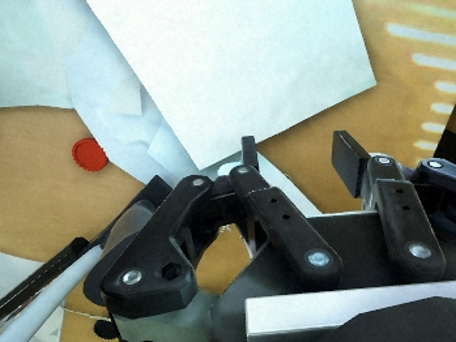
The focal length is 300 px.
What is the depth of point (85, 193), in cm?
29.7
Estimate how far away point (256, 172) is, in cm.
12.1
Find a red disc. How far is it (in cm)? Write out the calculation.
Pixel: (82, 149)
Edge pixels: (77, 141), (100, 169)
Apparent size = √((100 - 77)² + (169 - 141)²) = 36 px
Actual size ≈ 3.2 cm
Distance = focal length × actual size / apparent size = 300 × 3.2 / 36 = 26.7 cm
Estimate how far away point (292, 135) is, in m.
0.269
